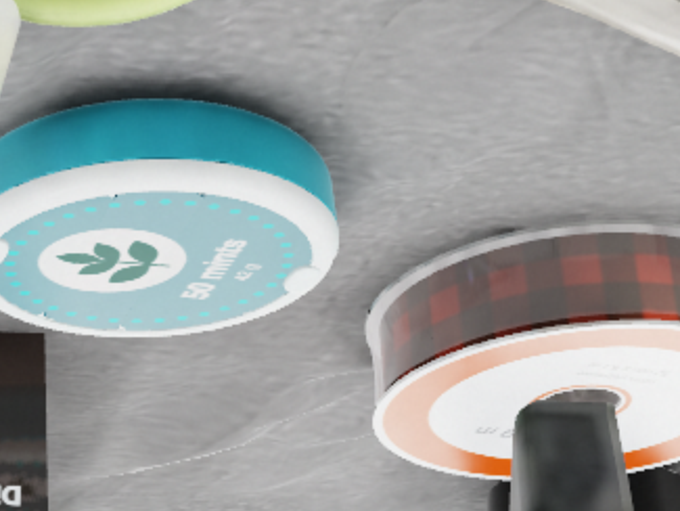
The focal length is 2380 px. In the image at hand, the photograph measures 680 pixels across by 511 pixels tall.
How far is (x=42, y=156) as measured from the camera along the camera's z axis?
465mm

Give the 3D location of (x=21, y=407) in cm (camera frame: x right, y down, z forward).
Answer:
(-7.4, 3.5, 56.1)

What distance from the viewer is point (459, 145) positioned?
0.497 meters

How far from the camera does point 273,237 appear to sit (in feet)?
1.594

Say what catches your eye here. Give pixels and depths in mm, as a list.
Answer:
- ribbon spool (666, 363): 549 mm

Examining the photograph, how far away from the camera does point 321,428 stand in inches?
25.12

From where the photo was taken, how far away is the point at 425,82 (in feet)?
1.553

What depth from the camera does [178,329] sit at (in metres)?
0.523

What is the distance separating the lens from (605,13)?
43.9cm

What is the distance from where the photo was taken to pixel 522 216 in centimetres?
53.2

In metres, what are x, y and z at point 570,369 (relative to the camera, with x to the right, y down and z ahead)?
(0.053, 0.026, 0.549)
